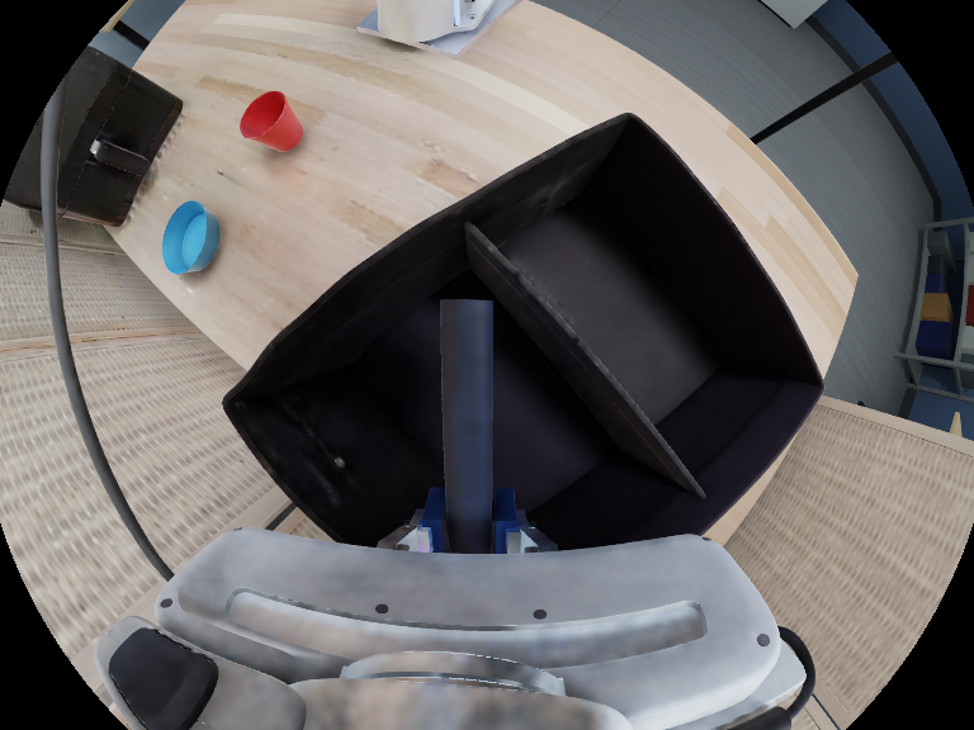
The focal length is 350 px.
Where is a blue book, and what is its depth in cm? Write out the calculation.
Pixel: (459, 321)
Edges: (442, 426), (491, 426)
Apparent span = 491 - 442 = 49 px
Actual span ~ 2.0 cm
Depth = focal length * actual span / apparent span = 350 * 2.0 / 49 = 14.3 cm
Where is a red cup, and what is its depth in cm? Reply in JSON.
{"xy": [273, 122], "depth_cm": 36.9}
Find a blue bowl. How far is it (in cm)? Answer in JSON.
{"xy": [184, 255], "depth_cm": 41.6}
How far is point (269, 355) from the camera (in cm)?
21.2
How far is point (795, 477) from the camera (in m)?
0.43
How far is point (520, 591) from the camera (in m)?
0.09
